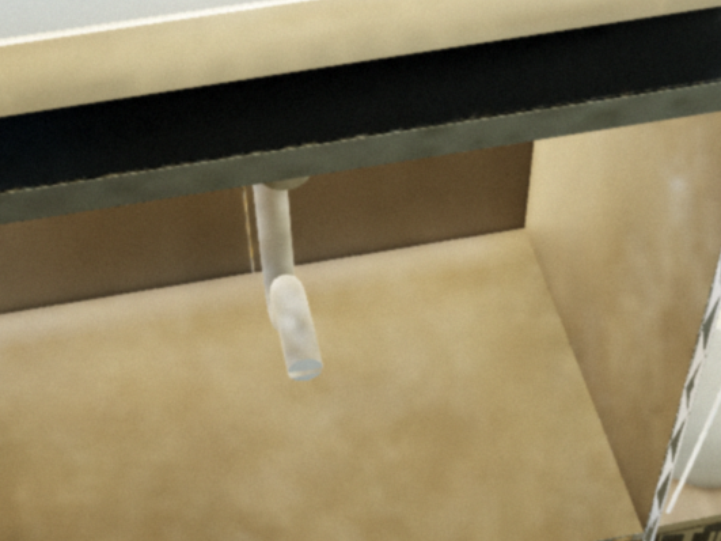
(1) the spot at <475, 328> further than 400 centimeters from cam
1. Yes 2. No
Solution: 2
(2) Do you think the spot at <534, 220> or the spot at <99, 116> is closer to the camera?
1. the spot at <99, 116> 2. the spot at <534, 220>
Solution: 1
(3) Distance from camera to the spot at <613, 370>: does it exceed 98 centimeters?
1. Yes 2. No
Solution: 1
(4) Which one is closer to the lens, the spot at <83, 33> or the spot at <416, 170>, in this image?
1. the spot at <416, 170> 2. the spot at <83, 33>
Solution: 2
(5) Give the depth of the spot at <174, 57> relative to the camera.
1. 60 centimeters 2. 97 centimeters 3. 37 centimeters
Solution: 2
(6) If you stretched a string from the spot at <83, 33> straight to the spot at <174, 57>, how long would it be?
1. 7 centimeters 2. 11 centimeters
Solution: 1
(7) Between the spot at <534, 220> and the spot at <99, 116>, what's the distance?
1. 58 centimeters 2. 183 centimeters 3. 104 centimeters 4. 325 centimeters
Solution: 3
